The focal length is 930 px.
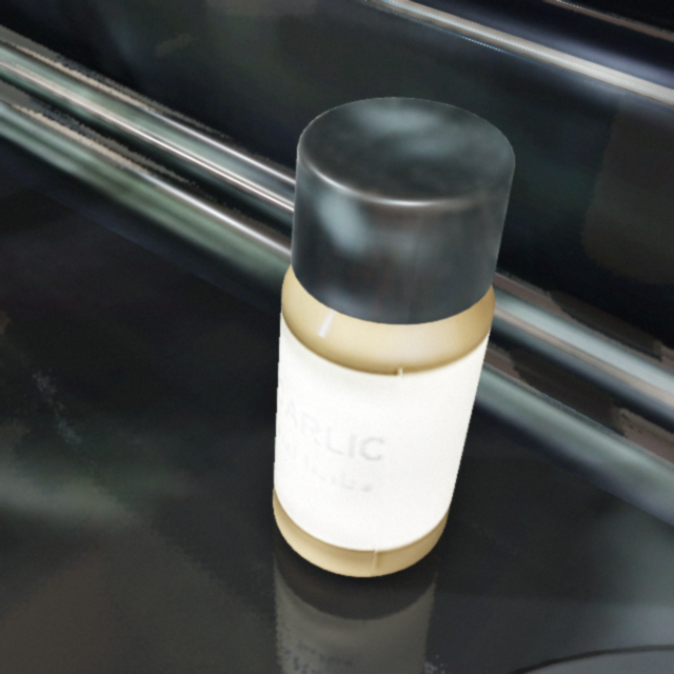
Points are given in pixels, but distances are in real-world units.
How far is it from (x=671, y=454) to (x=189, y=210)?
0.185 meters

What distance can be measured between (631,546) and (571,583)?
0.021 meters

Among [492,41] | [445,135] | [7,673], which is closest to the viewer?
[445,135]

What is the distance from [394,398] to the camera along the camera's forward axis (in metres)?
0.183

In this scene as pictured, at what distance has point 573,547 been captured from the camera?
23.4 cm

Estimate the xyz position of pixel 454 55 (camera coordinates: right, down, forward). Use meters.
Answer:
(0.032, -0.078, 0.257)

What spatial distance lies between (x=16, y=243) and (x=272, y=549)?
0.516 feet

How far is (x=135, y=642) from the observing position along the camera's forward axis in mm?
208

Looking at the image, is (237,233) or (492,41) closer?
(492,41)

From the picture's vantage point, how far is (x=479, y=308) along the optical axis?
0.602ft

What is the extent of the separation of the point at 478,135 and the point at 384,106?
0.066 feet

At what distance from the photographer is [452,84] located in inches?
10.30

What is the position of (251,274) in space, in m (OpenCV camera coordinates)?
(-0.029, -0.021, 0.314)

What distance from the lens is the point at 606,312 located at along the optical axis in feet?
0.863

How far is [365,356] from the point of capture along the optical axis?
177 millimetres

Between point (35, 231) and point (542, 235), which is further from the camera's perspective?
point (35, 231)

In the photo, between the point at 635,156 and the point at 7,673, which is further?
the point at 635,156

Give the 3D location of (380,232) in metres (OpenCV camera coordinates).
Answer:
(0.008, -0.018, 0.161)

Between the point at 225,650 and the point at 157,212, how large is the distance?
0.591 feet

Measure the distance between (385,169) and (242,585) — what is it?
110mm

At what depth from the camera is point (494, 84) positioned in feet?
0.830

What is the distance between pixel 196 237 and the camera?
1.080 feet

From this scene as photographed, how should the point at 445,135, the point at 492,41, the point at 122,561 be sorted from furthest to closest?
the point at 492,41 → the point at 122,561 → the point at 445,135
